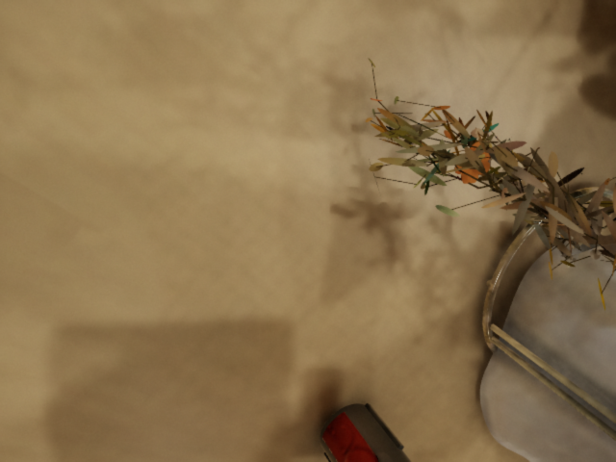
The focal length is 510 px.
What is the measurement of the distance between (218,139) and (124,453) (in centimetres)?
15.1

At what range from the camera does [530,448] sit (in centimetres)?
33.0

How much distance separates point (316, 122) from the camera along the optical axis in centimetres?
20.8

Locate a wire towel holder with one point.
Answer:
(511, 249)

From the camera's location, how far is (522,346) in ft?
0.952

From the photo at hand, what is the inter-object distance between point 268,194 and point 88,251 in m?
0.072

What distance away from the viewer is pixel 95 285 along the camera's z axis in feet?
0.637

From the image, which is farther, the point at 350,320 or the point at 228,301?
the point at 350,320

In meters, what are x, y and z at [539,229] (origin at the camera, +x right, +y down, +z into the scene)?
(0.076, 0.000, 0.169)

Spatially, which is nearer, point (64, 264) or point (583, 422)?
point (64, 264)

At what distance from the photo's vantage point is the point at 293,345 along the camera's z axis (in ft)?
0.830

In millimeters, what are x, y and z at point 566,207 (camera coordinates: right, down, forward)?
(74, -7, 148)

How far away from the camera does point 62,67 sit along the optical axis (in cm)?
16.0

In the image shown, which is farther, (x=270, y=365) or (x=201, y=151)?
(x=270, y=365)

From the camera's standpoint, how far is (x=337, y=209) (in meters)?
0.231

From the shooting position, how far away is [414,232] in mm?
259

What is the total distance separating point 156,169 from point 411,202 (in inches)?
4.86

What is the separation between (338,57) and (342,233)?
0.079m
